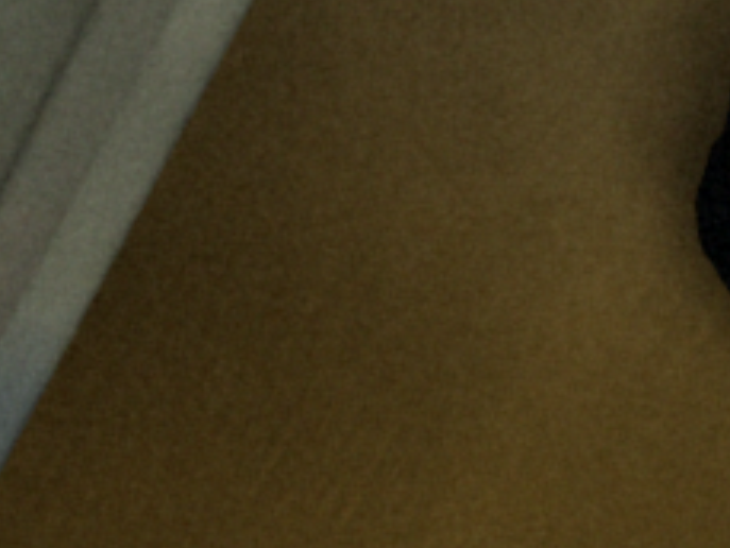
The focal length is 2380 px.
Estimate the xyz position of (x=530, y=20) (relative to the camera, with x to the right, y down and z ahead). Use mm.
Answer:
(27, -42, 391)

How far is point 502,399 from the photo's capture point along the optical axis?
0.41 meters

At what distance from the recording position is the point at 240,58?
393mm

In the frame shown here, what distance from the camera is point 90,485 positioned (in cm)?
42.1

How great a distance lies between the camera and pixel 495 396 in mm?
415

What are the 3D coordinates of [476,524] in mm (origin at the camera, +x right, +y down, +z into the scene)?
(20, 45, 423)

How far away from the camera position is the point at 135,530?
16.70 inches

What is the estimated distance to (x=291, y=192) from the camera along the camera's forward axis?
401 mm

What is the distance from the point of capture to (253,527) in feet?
1.39

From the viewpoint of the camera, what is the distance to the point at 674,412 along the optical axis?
41.6 centimetres

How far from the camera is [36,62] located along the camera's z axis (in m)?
0.39
